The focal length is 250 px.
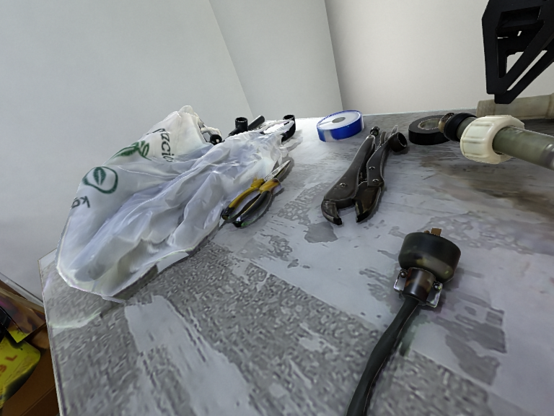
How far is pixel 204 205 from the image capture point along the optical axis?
35.3 cm

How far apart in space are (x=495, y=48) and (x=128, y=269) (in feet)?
1.546

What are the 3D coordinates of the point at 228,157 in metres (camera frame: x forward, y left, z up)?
(0.431, 0.086, 0.089)

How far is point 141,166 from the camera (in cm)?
39.0

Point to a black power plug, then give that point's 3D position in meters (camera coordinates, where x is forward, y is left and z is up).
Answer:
(427, 258), at (0.172, -0.105, -0.036)

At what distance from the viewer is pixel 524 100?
306 millimetres

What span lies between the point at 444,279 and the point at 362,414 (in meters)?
0.103

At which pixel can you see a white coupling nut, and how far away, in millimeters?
(478,144), 206 millimeters

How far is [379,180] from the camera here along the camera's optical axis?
29.5 centimetres

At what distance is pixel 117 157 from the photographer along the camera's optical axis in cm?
37.5

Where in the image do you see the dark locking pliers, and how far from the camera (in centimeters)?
(345, 191), 29.7 centimeters

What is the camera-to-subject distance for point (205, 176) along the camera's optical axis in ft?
1.226

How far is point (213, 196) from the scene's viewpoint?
14.26 inches

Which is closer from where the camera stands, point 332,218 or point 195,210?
point 332,218

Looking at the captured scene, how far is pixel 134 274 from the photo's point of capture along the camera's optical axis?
29.8 centimetres

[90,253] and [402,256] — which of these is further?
[90,253]

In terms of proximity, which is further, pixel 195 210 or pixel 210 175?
pixel 210 175

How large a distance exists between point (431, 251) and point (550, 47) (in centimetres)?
28.7

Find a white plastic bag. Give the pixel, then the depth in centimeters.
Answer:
(158, 198), 33.1 centimeters

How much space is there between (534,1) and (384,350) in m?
0.332

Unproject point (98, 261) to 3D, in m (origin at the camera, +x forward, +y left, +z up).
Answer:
(0.274, 0.199, -0.059)
